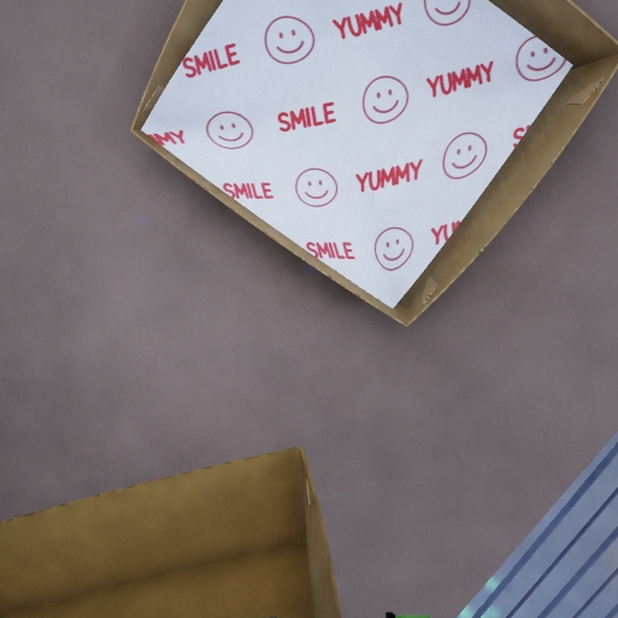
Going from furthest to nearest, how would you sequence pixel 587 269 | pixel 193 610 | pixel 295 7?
pixel 587 269
pixel 295 7
pixel 193 610

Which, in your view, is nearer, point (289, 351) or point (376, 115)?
point (376, 115)

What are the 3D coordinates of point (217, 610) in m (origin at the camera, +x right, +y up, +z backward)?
(-0.029, -0.097, -0.184)

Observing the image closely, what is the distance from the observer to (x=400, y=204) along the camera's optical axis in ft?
0.876

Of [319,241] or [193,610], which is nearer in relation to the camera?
[193,610]

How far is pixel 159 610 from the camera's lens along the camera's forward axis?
19.0cm

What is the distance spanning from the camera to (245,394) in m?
0.304

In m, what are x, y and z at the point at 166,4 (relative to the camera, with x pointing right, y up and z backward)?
(-0.062, 0.132, -0.266)

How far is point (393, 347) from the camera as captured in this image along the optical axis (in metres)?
0.292

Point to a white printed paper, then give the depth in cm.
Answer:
(312, 121), 26.9 cm

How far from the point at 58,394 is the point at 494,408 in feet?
0.744

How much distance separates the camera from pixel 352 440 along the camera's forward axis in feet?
1.000

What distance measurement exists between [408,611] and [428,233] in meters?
0.211

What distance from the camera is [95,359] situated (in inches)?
12.09

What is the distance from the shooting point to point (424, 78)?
0.260 metres

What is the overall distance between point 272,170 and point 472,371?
13.4cm

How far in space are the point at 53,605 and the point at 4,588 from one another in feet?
0.062

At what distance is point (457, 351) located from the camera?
0.289m
